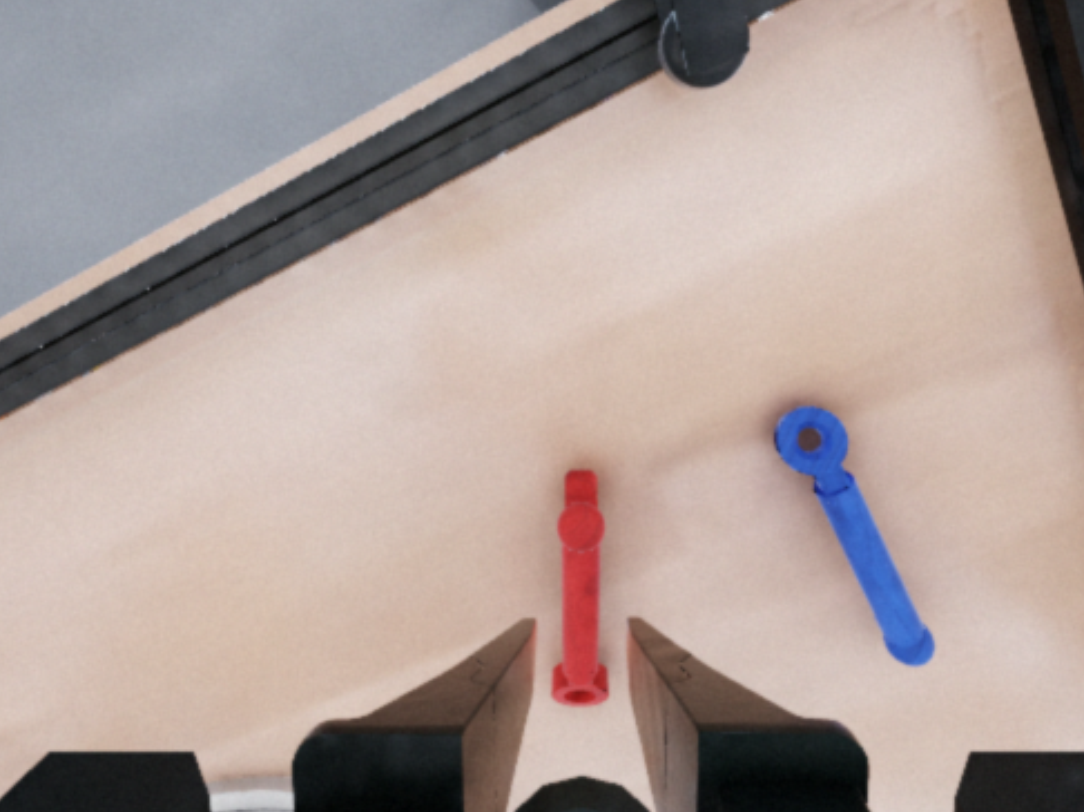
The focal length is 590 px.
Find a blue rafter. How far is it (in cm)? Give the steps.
Pixel: (915, 643)
Edges: (795, 408), (923, 664)
Apparent size = √((923 - 795)² + (664 - 408)²) = 286 px
Real size ≈ 9.8 cm
Distance from the camera = focal length · real size / apparent size = 590 · 9.8 / 286 = 20.2 cm
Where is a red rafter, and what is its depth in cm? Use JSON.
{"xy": [578, 523], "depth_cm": 18.6}
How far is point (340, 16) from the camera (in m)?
0.92
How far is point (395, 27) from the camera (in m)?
0.92
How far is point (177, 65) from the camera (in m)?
0.94
